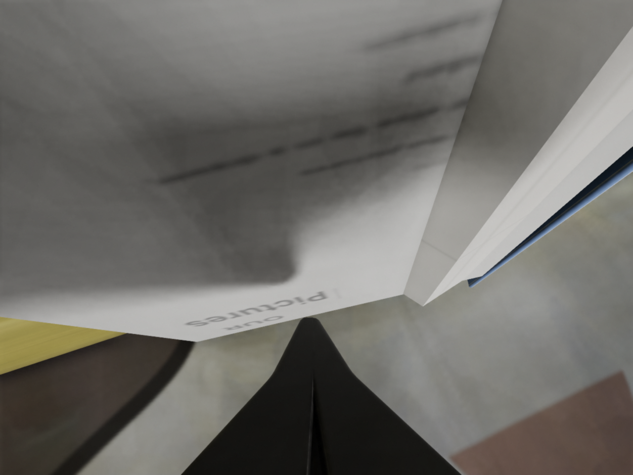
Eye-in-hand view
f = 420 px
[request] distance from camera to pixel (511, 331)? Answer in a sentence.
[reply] That's 25.3 cm.
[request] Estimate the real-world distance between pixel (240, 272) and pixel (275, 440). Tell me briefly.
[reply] Roughly 5.3 cm.
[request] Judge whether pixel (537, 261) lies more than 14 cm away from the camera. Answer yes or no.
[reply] yes
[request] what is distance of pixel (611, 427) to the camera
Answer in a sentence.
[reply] It's about 22.8 cm away.
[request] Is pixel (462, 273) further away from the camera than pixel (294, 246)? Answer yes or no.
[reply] yes
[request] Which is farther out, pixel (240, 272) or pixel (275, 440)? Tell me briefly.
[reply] Probably pixel (240, 272).
